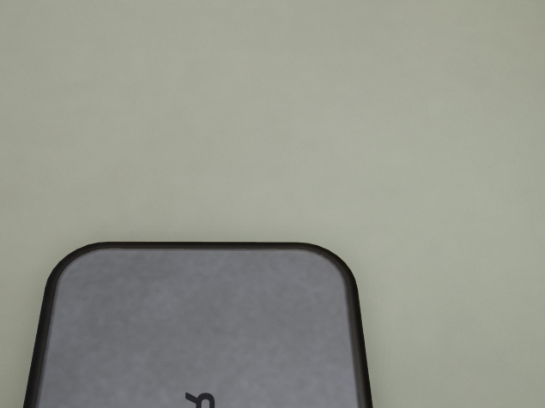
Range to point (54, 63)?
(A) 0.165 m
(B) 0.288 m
A

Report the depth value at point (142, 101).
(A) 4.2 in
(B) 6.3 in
B

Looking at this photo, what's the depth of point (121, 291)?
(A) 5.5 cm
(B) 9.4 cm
B

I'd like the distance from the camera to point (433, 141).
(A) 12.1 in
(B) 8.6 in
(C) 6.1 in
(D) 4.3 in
C

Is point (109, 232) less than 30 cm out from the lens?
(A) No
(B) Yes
B

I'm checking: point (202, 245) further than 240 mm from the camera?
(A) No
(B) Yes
A

